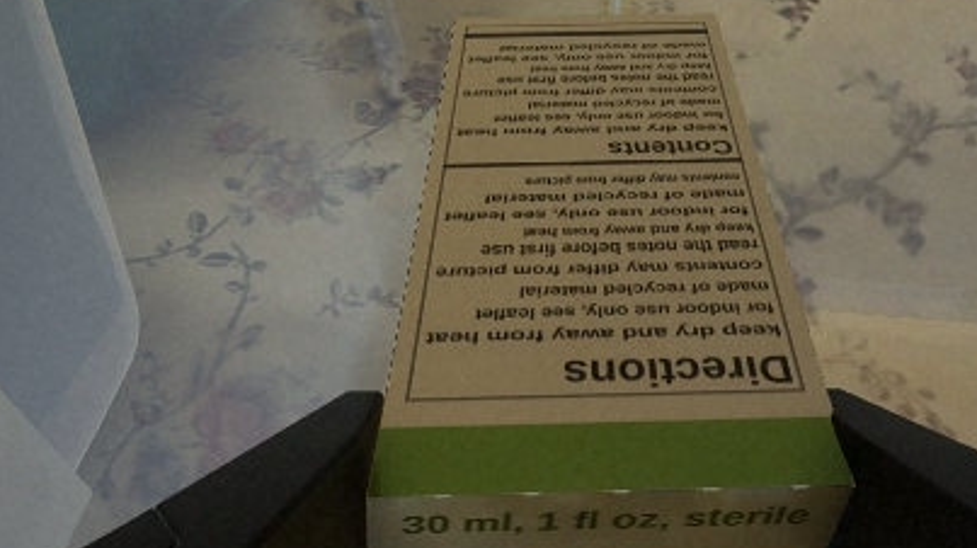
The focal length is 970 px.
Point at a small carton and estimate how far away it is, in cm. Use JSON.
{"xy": [532, 403], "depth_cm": 9.8}
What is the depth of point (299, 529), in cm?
7.6
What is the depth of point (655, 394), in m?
0.099
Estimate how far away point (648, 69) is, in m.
0.153
